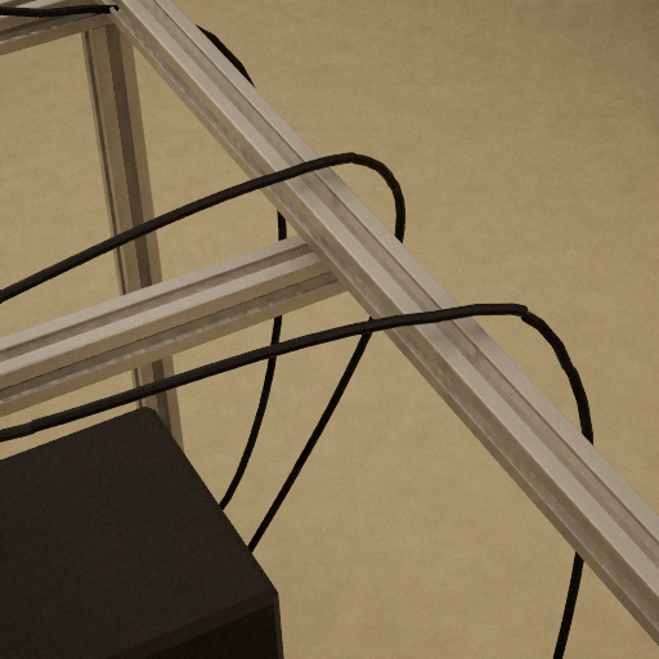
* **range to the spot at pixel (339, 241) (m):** 0.647
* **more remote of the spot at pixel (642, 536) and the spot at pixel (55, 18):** spot at pixel (55, 18)
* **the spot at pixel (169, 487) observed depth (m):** 0.897
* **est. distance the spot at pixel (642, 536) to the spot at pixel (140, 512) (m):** 0.398
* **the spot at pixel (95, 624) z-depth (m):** 0.829
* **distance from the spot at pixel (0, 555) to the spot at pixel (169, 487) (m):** 0.092
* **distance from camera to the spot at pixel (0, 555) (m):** 0.865
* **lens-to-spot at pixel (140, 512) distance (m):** 0.884
